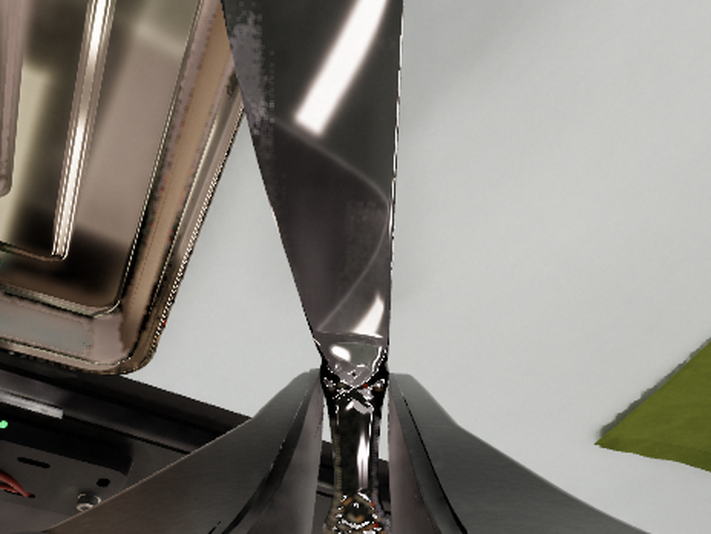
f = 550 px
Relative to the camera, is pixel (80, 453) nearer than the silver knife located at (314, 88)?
No.
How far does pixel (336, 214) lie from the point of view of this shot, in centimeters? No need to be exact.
8cm.
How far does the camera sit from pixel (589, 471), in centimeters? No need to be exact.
32cm.
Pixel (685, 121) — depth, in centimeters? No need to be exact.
17cm.
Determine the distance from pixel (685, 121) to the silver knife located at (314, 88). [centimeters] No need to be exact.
15cm.
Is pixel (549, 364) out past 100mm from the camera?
Yes.
